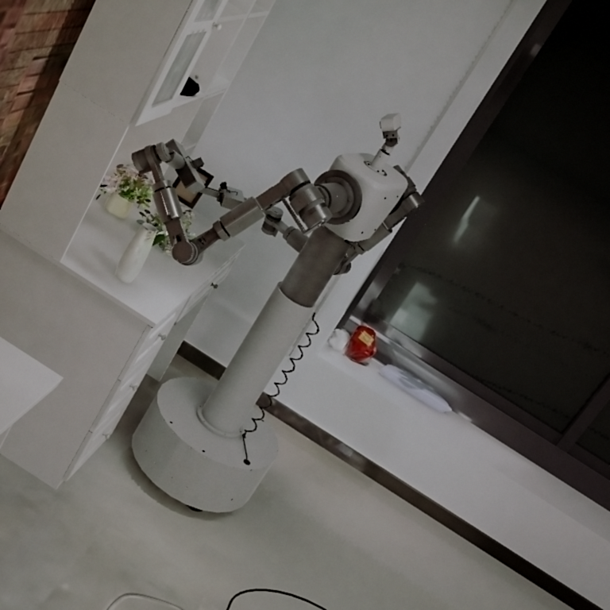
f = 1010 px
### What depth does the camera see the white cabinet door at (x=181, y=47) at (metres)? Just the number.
2.96

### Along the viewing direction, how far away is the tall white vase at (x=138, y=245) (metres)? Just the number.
3.20

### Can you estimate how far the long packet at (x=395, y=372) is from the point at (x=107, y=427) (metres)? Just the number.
1.55

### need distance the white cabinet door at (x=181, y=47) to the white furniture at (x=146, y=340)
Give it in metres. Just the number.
0.92

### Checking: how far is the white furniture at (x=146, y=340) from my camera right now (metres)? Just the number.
3.22

